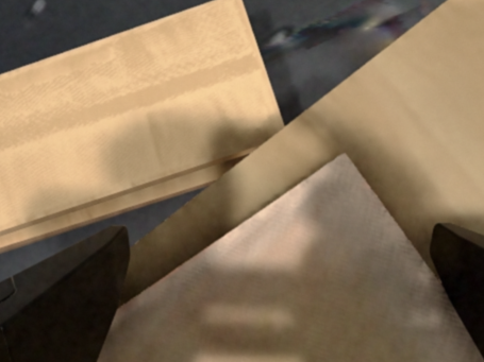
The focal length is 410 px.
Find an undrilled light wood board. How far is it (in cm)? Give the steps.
Pixel: (149, 118)
Edge pixels: (21, 66), (71, 212)
Size in pixels = √((71 − 21)² + (212 − 66)²) = 154 px
Real size ≈ 9.1 cm
Depth = focal length × real size ÷ size in pixels = 410 × 9.1 ÷ 154 = 24.2 cm
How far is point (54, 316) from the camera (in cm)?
7.4
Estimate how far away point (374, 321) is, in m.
0.111
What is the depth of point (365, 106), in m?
0.132
